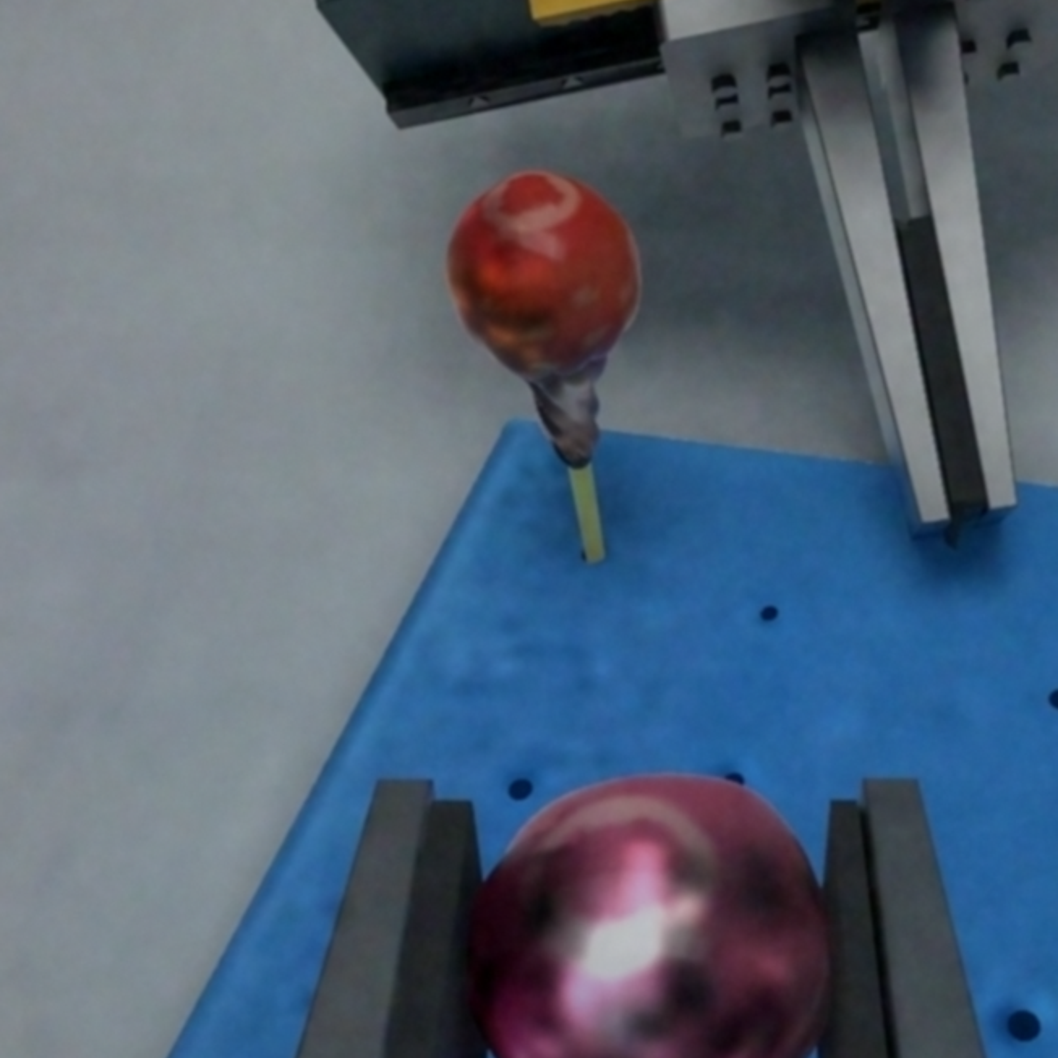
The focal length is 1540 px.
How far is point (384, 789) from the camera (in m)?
0.112
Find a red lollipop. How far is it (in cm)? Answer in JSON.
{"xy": [540, 235], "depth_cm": 18.8}
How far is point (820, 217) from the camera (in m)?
0.303
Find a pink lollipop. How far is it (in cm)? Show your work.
Location: (658, 938)
Endpoints: (467, 960), (826, 1023)
Apparent size = sqrt((826 - 467)^2 + (1023 - 960)^2) = 364 px
Real size ≈ 2.6 cm
Depth = focal length * real size / apparent size = 1540 * 2.6 / 364 = 11.0 cm
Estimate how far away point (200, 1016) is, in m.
0.201
